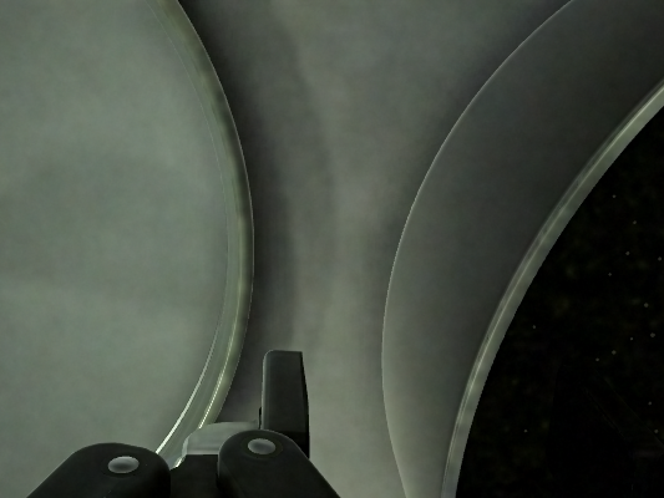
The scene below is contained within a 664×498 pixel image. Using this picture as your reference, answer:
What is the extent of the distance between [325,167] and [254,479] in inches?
5.35

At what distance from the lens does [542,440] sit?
10.20 inches

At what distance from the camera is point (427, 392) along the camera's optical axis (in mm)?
164

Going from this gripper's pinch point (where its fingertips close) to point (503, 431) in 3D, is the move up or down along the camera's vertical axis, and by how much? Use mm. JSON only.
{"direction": "down", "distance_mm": 25}

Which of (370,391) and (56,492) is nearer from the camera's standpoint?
(56,492)

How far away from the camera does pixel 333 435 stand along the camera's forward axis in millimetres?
258

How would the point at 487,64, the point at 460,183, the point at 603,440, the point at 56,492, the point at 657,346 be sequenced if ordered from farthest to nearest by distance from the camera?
the point at 657,346, the point at 487,64, the point at 460,183, the point at 603,440, the point at 56,492

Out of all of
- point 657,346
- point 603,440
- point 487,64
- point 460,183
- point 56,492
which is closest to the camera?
point 56,492

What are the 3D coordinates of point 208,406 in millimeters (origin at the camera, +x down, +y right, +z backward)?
(43, -34, -236)

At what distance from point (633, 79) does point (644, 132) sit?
0.10m

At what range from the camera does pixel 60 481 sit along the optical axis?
108mm

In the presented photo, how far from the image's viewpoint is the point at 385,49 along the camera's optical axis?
229 millimetres

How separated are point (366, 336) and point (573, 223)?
0.07m

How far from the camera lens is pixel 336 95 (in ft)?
0.76

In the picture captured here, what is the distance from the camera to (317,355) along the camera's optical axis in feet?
0.82

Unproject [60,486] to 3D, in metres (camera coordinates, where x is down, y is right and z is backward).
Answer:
(0.030, -0.034, -0.107)

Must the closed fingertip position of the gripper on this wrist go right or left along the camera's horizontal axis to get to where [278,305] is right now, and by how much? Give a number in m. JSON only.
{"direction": "left", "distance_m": 0.034}

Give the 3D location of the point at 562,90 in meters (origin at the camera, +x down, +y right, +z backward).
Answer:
(-0.029, 0.043, -0.161)

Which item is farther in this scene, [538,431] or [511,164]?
[538,431]

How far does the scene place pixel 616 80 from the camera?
0.14m

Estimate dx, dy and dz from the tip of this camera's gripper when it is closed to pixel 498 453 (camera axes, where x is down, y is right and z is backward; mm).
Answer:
(32, 32, -88)

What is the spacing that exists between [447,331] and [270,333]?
0.10 m

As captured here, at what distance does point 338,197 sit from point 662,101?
0.12 metres

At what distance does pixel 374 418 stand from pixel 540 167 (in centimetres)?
13.0

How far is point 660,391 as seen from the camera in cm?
25.7

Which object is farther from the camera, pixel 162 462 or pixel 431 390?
pixel 431 390

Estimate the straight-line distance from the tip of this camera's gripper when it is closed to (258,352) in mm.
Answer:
88
